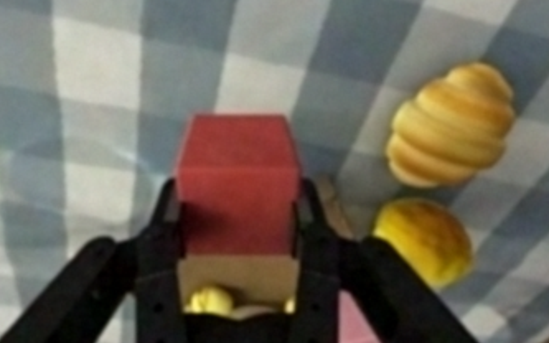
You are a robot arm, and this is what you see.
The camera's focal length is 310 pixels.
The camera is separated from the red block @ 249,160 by 12.4 centimeters.
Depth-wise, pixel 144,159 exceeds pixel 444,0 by 4.7 centimeters.
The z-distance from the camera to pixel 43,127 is 19.9 centimeters.
